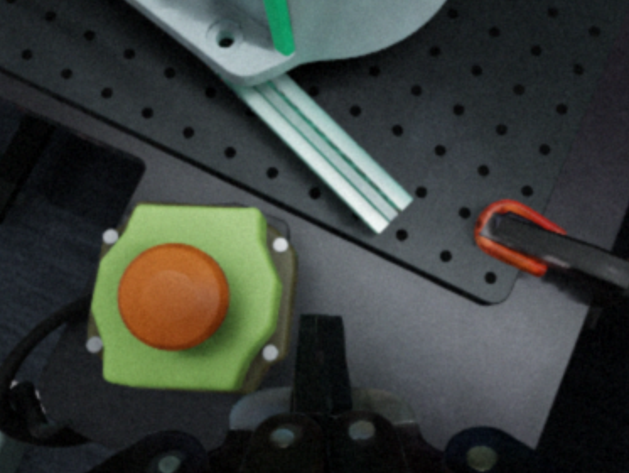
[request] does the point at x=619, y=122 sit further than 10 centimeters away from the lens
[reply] Yep.
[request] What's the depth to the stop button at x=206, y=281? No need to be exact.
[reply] 20 centimeters.
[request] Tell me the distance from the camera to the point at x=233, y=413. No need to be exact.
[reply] 10 centimeters.
